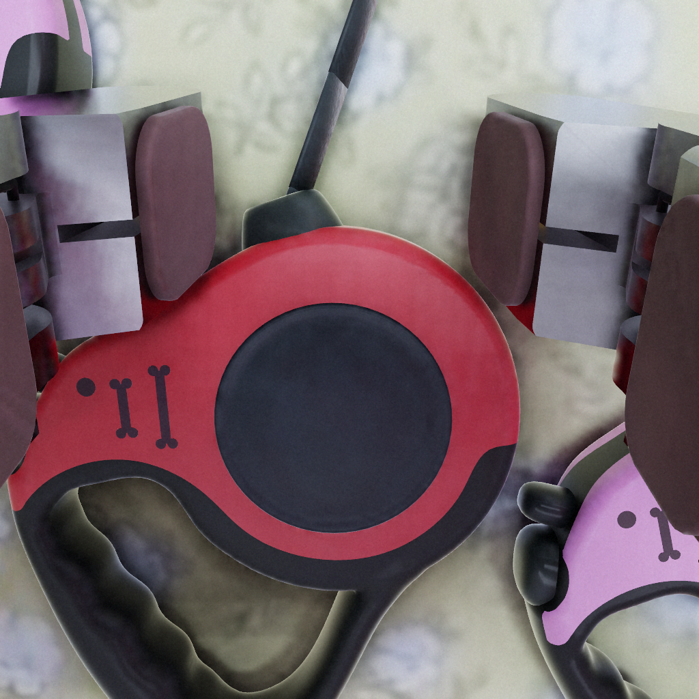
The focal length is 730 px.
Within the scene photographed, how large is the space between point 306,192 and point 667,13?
90mm

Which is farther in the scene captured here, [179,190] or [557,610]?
[557,610]

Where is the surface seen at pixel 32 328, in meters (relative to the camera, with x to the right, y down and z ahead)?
(-0.043, -0.003, 0.100)

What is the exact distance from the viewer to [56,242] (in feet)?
0.348

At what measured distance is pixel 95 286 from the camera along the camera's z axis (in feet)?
0.363

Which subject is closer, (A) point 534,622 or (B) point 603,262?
(B) point 603,262

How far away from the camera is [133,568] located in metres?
0.181

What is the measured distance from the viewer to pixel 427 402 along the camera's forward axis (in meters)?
0.143

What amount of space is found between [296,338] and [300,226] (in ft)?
0.071

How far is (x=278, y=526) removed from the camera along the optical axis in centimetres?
14.9

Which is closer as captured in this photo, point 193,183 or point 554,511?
point 193,183

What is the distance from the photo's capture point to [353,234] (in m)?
0.140

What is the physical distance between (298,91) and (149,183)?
6.5 centimetres

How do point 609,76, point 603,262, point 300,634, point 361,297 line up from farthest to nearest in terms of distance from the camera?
point 300,634
point 609,76
point 361,297
point 603,262

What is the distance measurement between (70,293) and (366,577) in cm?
8.3

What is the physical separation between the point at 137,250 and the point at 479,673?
0.457 feet

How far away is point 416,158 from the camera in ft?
0.541

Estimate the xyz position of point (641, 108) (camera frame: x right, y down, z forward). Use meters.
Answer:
(0.049, -0.040, 0.122)

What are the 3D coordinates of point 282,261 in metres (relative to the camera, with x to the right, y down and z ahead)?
(-0.013, -0.017, 0.140)

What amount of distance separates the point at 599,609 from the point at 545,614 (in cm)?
1.1

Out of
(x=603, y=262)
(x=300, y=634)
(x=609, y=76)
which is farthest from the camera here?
(x=300, y=634)

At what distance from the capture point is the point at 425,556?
15.1 centimetres

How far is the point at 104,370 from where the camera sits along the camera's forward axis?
0.145 meters
